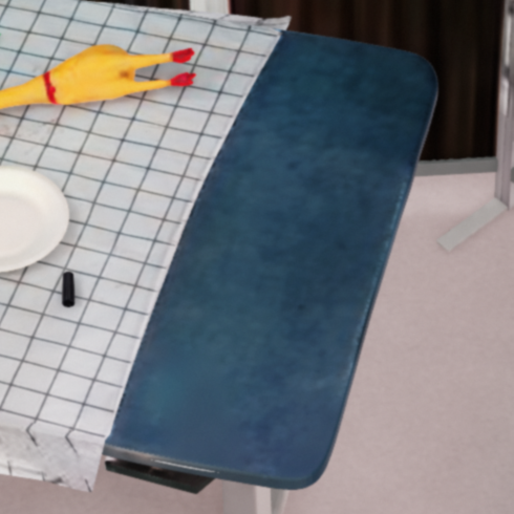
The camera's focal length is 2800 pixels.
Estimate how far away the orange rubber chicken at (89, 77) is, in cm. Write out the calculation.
Physical span ≈ 6.9 cm
Edges: (85, 49), (93, 101)
Span in the image = √((93 − 85)² + (101 − 49)²) = 53 px
Distance = focal length × physical span ÷ span in the image = 2800 × 6.9 ÷ 53 = 364.5 cm
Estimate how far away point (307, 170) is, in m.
3.60
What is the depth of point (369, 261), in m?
3.48
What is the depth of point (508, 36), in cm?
419.5
